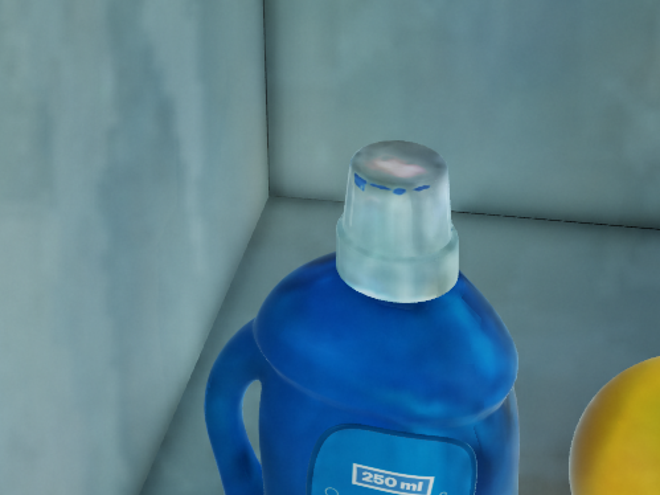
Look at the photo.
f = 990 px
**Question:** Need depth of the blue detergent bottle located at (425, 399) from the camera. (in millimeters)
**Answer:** 196

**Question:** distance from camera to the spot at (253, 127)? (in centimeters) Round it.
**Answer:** 40

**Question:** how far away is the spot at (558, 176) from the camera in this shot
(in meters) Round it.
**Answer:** 0.42

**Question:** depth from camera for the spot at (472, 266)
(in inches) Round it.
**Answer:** 16

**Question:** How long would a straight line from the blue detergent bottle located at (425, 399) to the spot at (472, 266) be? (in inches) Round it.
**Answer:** 8

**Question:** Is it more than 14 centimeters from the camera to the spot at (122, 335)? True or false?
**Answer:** True.

